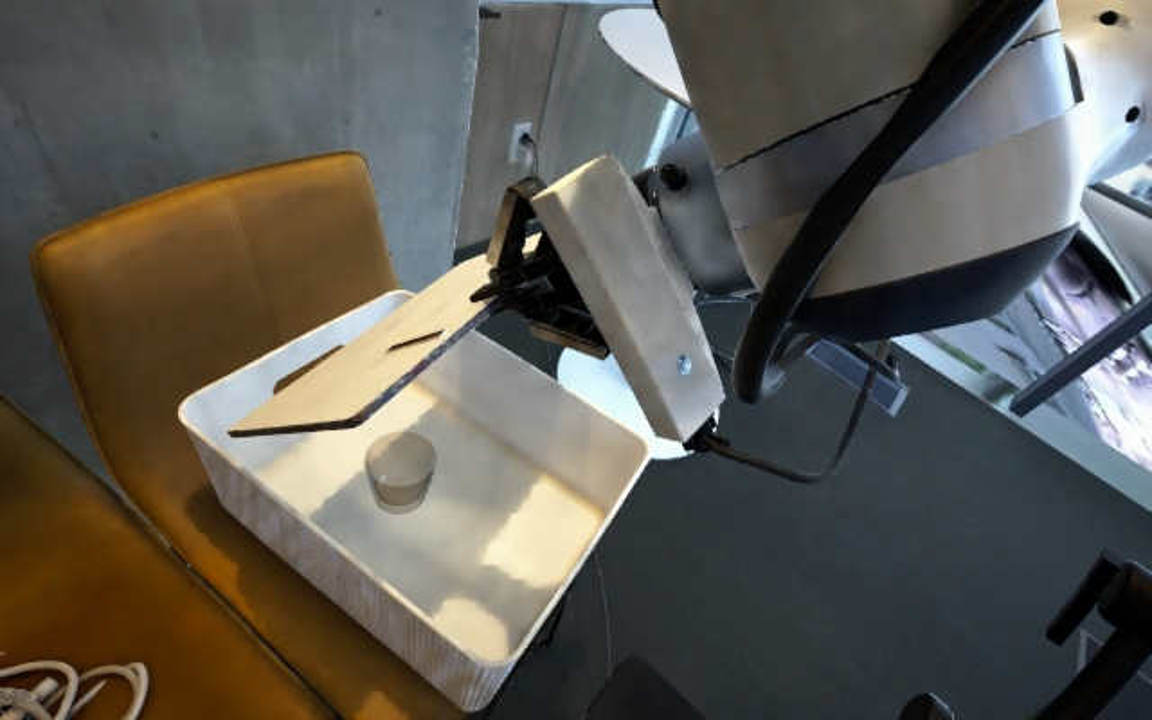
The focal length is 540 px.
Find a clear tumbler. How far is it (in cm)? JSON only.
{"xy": [404, 465], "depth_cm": 65.7}
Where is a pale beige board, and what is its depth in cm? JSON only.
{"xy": [333, 396], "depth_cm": 35.3}
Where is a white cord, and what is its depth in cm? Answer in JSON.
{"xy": [24, 702], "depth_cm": 44.3}
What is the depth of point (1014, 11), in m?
0.12
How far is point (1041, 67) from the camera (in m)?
0.13
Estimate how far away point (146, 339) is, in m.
0.53
